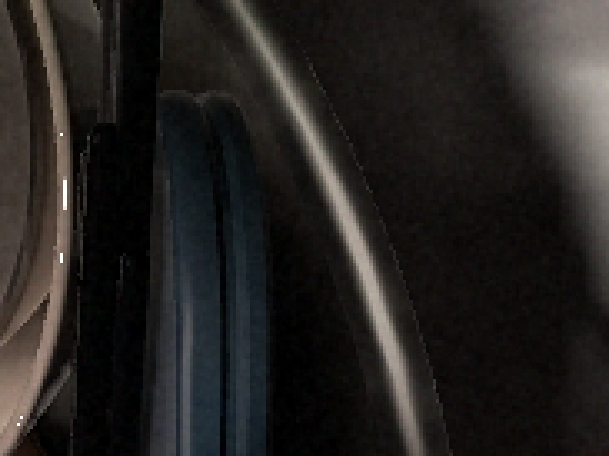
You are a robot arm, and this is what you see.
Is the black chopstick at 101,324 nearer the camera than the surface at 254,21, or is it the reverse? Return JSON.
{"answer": "surface at 254,21"}

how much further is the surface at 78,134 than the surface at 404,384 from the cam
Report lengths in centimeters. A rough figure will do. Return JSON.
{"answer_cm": 3}

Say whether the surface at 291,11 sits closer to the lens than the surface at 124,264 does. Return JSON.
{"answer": false}

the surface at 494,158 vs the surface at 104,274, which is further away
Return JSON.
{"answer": "surface at 494,158"}

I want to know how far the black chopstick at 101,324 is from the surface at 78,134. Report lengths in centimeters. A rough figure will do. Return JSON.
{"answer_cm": 3}

